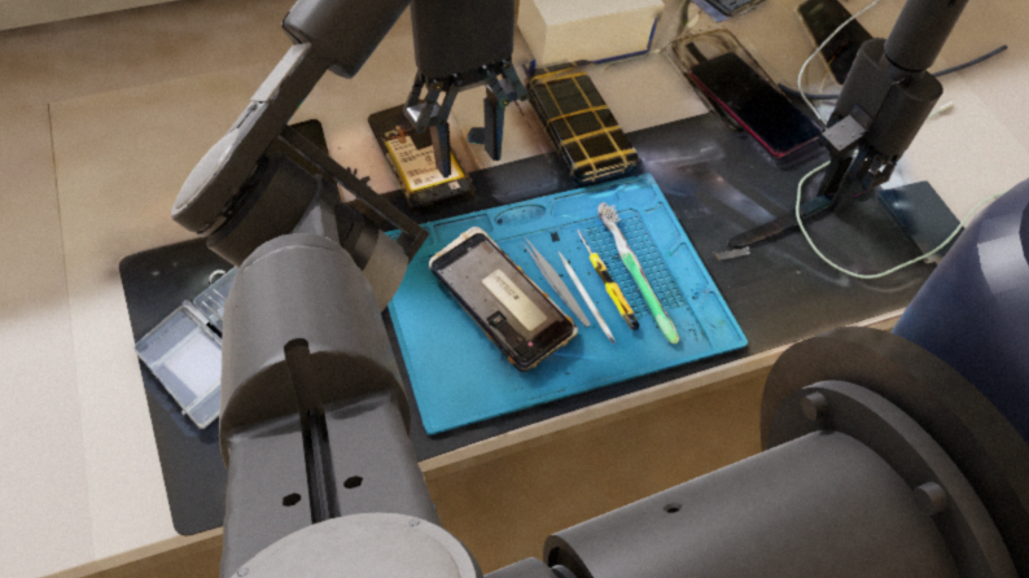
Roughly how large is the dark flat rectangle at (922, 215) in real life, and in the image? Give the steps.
True size ≈ 8.3 cm
Edge pixels: (900, 186), (943, 243)
Size in pixels = √((943 − 900)² + (243 − 186)²) = 71 px
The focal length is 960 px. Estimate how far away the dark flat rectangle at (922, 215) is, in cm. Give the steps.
Distance from the camera = focal length × true size ÷ size in pixels = 960 × 8.3 ÷ 71 = 112.2 cm
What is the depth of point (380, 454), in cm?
37.6
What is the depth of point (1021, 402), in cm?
34.2
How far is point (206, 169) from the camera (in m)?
0.600
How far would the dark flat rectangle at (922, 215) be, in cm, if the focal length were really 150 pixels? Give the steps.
Distance from the camera = focal length × true size ÷ size in pixels = 150 × 8.3 ÷ 71 = 17.5 cm
